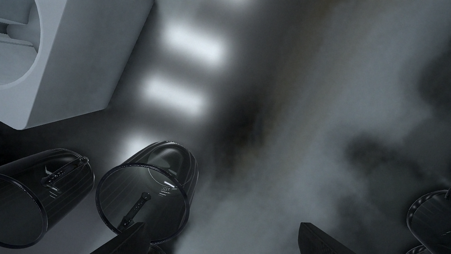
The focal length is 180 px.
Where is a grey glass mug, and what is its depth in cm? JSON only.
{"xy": [55, 184], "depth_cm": 12.1}
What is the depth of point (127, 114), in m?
0.143
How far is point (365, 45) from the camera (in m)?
0.122
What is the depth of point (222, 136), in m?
0.144
